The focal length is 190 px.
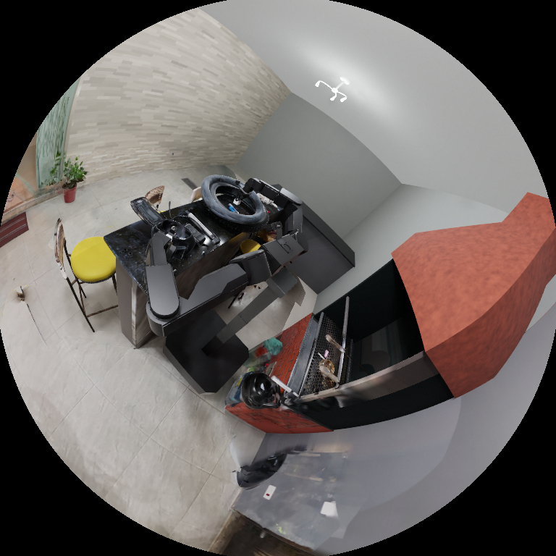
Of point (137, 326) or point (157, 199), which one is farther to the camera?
point (157, 199)

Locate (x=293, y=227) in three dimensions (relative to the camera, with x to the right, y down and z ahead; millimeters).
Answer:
(87, -281, 1060)

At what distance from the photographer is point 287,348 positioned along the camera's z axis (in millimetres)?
1482

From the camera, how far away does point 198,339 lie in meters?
1.493

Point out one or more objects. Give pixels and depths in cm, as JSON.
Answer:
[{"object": "grey inner tube", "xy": [230, 215], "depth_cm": 113.7}, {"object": "metal grill grate", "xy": [302, 360], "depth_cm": 124.7}, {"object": "white hand pump", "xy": [187, 213], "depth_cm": 106.4}, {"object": "yellow chair", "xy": [97, 259], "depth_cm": 80.9}, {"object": "black tool bag", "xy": [154, 218], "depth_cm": 80.9}]

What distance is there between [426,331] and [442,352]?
0.105 meters

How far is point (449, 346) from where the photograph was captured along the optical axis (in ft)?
1.443

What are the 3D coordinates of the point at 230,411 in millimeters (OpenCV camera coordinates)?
(-423, 1192, 1419)

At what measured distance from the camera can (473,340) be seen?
39.4 centimetres

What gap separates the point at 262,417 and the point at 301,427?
307mm

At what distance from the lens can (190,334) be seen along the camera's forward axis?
147.7 centimetres

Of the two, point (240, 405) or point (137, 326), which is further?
point (240, 405)

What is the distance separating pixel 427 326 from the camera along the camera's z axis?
0.549 metres

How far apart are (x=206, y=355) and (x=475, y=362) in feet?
5.664

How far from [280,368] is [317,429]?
0.546m

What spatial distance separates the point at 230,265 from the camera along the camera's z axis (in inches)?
25.13

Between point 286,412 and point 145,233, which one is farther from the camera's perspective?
point 286,412

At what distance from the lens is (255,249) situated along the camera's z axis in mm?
1865
